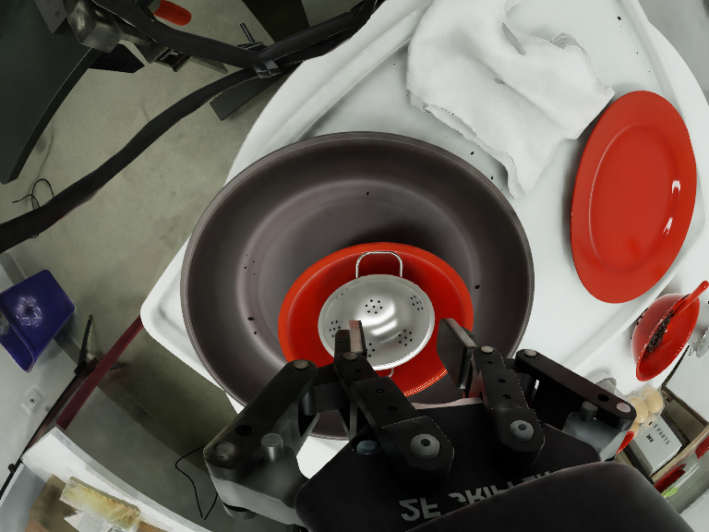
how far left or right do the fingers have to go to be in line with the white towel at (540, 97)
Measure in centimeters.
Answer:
Right 12.1 centimeters.
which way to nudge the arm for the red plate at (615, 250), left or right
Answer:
Right.
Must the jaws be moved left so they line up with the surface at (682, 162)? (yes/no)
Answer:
No.
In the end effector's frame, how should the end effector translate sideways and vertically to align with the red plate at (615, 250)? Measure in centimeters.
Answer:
Right 29.6 centimeters / up 2.5 centimeters.
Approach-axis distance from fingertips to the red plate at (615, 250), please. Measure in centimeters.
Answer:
Around 12.2 centimeters.
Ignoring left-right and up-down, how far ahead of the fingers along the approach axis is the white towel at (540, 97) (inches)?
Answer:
Around 2.2 inches.
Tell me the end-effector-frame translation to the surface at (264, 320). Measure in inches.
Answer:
Left 4.3 inches / down 2.0 inches / forward 5.6 inches.
